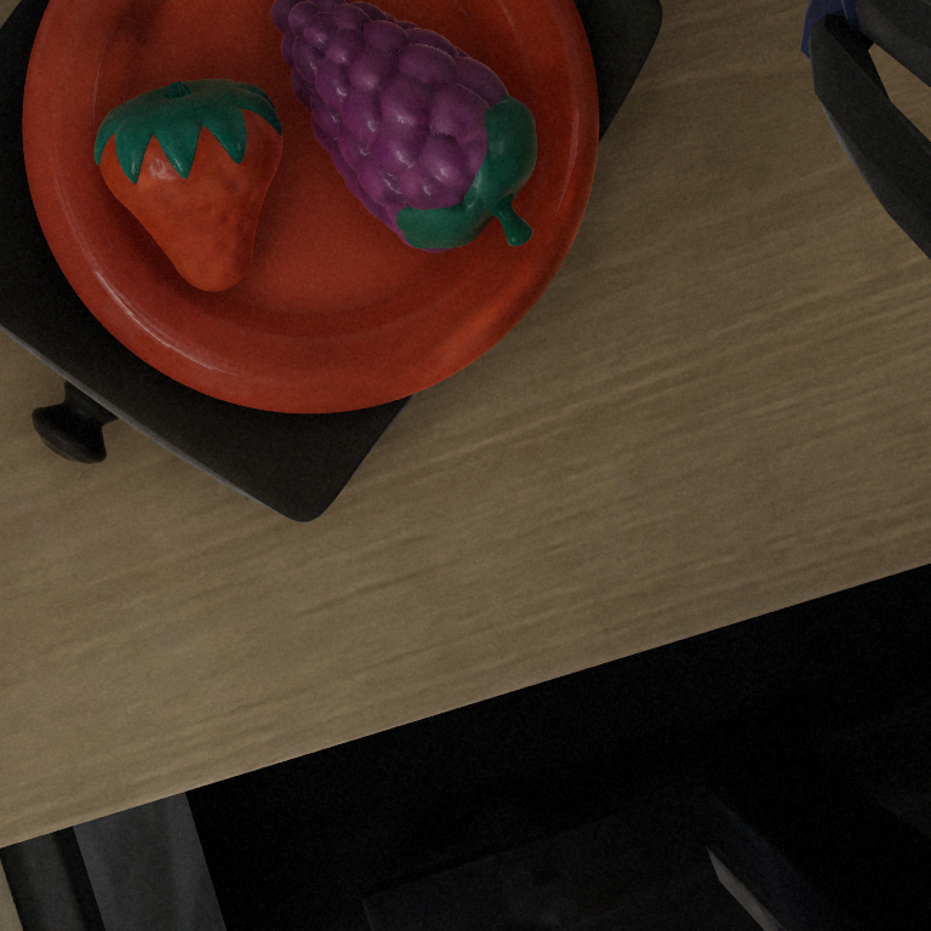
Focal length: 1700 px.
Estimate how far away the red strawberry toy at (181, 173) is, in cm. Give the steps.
Physical size ≈ 4.2 cm
Endpoints: (94, 148), (264, 197)
Apparent size = √((264 − 94)² + (197 − 148)²) = 177 px
Depth = focal length × physical size ÷ apparent size = 1700 × 4.2 ÷ 177 = 40.3 cm
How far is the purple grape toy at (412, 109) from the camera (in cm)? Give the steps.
Physical size ≈ 4.1 cm
Endpoints: (344, 178), (467, 54)
Apparent size = √((467 − 344)² + (178 − 54)²) = 175 px
Depth = focal length × physical size ÷ apparent size = 1700 × 4.1 ÷ 175 = 39.8 cm
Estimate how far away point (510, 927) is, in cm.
125.1
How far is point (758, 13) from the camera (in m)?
0.506
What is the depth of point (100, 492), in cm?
50.8
